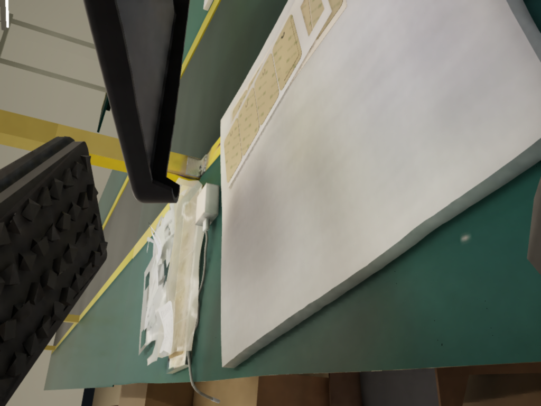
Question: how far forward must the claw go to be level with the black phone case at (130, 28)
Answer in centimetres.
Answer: 6.2cm.

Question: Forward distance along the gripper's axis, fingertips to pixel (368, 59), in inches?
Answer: 12.7in.

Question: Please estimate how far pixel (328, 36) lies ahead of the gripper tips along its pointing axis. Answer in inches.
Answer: 15.9in.

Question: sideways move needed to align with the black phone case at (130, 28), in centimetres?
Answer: Left 5.2cm.

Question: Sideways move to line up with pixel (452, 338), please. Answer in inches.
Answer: Right 3.5in.

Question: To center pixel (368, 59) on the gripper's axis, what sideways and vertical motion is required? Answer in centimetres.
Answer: Right 5.4cm, down 1.9cm.

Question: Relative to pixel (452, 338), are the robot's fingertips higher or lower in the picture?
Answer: Higher.

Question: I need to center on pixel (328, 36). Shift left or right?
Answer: Right.

